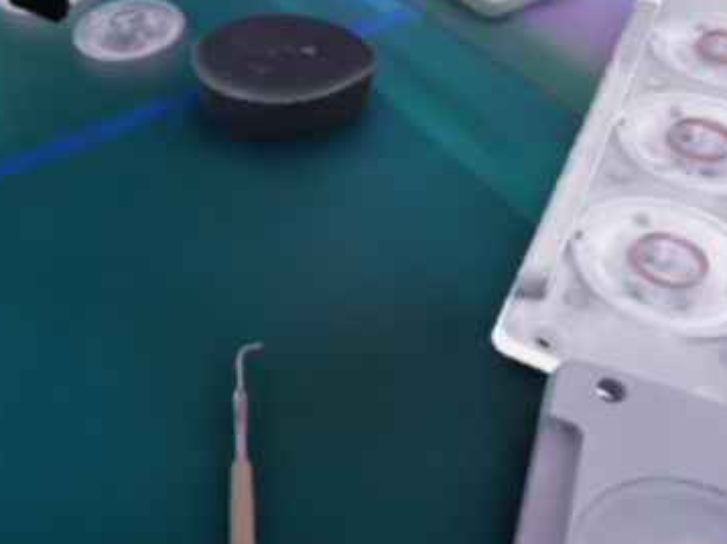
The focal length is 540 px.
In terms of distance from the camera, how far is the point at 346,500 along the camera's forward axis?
0.142m

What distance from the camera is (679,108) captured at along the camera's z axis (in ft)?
0.823

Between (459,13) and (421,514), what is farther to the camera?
(459,13)

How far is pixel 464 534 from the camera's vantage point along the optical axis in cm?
14.2

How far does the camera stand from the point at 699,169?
0.229 m

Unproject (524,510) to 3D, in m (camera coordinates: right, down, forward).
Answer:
(0.036, 0.059, 0.139)

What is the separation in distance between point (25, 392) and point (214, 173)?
0.360 ft

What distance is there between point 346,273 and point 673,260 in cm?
10.1

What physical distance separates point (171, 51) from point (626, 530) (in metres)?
0.256

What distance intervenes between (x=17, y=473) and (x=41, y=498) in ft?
0.036

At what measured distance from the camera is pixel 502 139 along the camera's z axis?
23.8 cm

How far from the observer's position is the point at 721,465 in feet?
0.493

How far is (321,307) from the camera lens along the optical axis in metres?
0.180

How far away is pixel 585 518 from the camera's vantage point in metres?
0.138

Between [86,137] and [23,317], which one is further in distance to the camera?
[86,137]

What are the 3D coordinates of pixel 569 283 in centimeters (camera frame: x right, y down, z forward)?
(5.8, 0.5, 18.7)

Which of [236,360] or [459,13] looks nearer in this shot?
[236,360]

